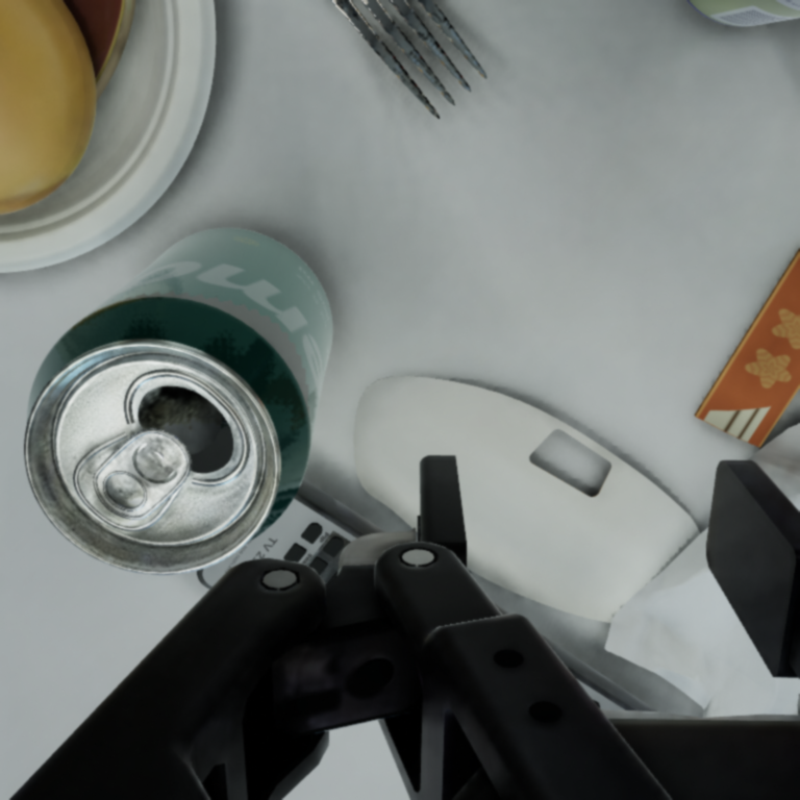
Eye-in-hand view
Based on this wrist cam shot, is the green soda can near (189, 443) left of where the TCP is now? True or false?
True.
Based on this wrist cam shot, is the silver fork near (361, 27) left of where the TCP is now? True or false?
True.
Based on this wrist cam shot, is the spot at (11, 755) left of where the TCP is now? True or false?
True.
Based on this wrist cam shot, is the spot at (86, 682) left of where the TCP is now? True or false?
True.
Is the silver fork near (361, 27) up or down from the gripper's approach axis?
Up.
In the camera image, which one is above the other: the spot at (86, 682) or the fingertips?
The fingertips.
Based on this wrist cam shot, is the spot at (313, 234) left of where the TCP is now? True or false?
True.
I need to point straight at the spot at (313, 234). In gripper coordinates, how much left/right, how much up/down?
Left: 6.7 cm, up: 2.9 cm.
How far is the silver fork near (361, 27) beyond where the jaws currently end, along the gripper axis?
13.8 cm.
